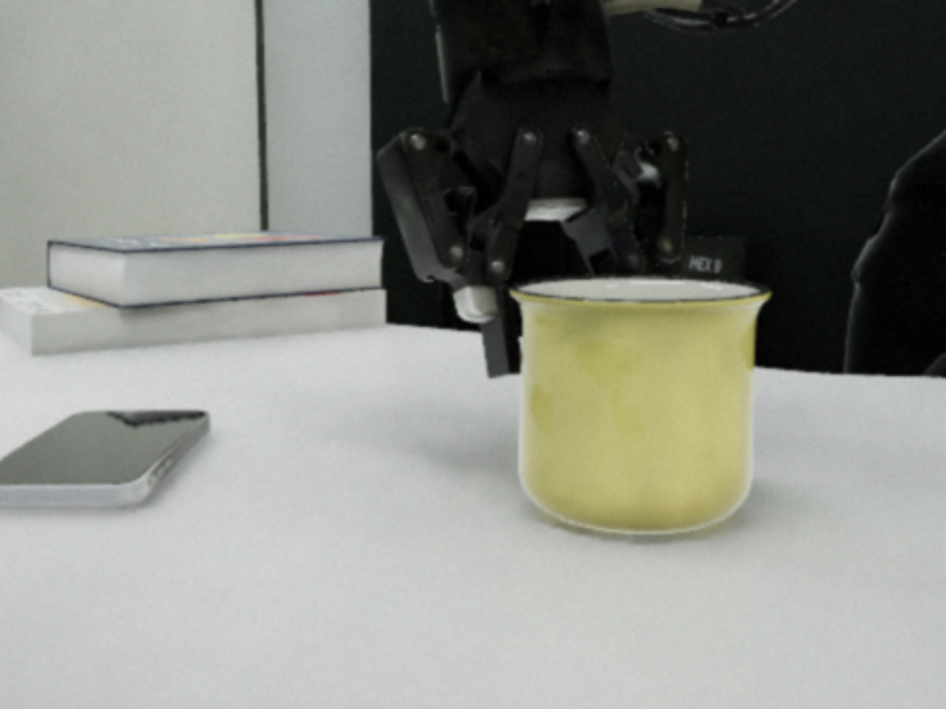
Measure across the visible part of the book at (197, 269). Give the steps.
True size ≈ 29.7 cm
Edge pixels: (47, 276), (380, 261)
Apparent size = √((380 - 47)² + (276 - 261)²) = 333 px
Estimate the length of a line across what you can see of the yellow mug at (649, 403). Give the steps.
True size ≈ 8.4 cm
Edge pixels: (520, 403), (752, 403)
Apparent size = 752 - 520 = 232 px
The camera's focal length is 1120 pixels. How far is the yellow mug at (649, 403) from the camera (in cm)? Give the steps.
Depth = focal length · true size / apparent size = 1120 · 8.4 / 232 = 40.6 cm
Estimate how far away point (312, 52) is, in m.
1.511
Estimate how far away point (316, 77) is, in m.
1.512
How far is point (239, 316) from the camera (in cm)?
89.8
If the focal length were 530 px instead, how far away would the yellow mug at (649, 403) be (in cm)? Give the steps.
Depth = focal length · true size / apparent size = 530 · 8.4 / 232 = 19.2 cm
